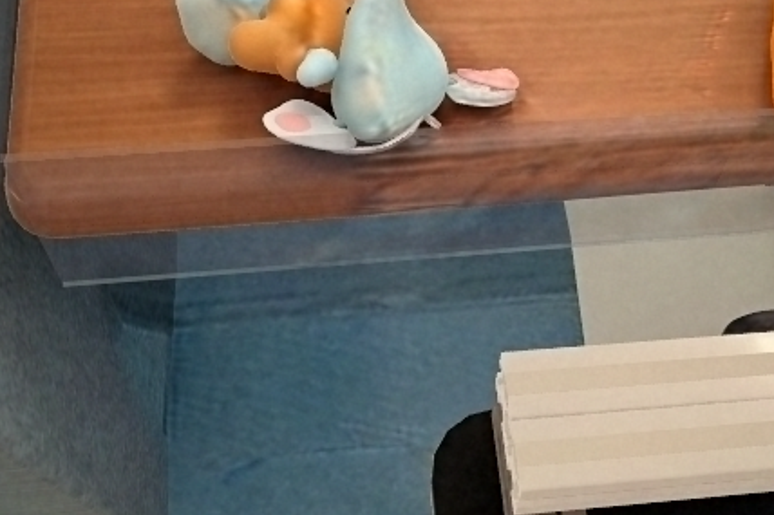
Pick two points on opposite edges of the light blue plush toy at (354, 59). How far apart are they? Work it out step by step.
True span ~ 10.7 cm
Opposite edges: (181, 23), (515, 93)
Span in pixels = sqrt((515 - 181)**2 + (93 - 23)**2) = 341 px
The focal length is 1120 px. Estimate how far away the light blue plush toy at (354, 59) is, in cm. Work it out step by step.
Distance from the camera = focal length * true span / span in pixels = 1120 * 10.7 / 341 = 35.1 cm
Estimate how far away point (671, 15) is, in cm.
39.1
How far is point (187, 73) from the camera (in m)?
0.365
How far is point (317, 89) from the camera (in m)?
0.357
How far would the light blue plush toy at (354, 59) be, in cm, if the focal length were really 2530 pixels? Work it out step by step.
Distance from the camera = focal length * true span / span in pixels = 2530 * 10.7 / 341 = 79.4 cm
